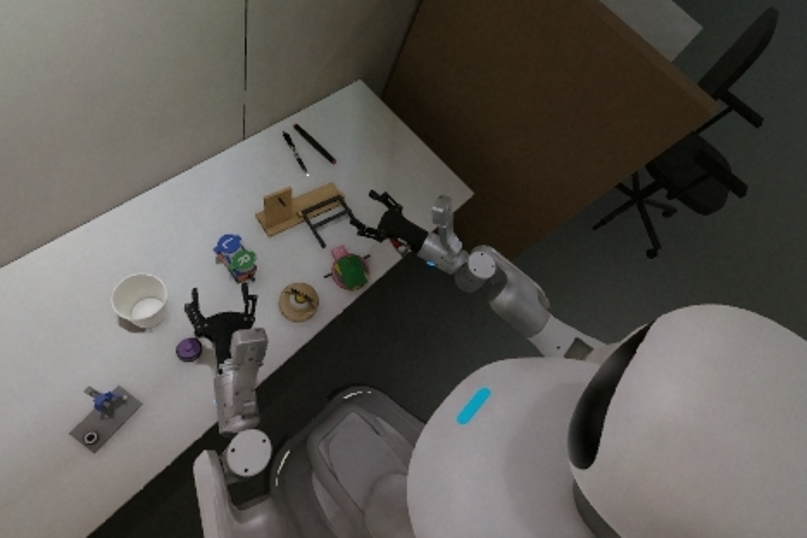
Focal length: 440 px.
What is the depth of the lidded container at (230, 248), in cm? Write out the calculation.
True size ≈ 9.5 cm
Opposite edges: (220, 237), (250, 270)
Apparent size = √((250 − 220)² + (270 − 237)²) = 45 px
Depth = focal length × true size ÷ apparent size = 440 × 9.5 ÷ 45 = 92.9 cm
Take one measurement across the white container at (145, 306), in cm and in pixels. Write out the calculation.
True size ≈ 10.3 cm
Opposite edges: (117, 284), (167, 312)
Apparent size = √((167 − 117)² + (312 − 284)²) = 57 px
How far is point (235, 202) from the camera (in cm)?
107.0
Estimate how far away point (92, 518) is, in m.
0.74
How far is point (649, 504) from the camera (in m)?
0.27
